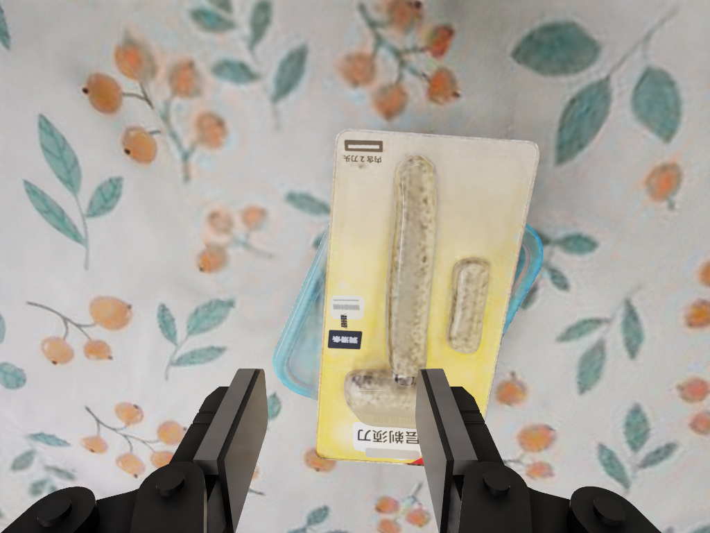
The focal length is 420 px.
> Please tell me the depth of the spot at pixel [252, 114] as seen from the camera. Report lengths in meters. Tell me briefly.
0.239 m, roughly.
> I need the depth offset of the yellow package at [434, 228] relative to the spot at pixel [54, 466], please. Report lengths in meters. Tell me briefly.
-0.127 m, approximately.
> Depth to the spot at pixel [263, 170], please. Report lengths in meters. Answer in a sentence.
It's roughly 0.250 m from the lens.
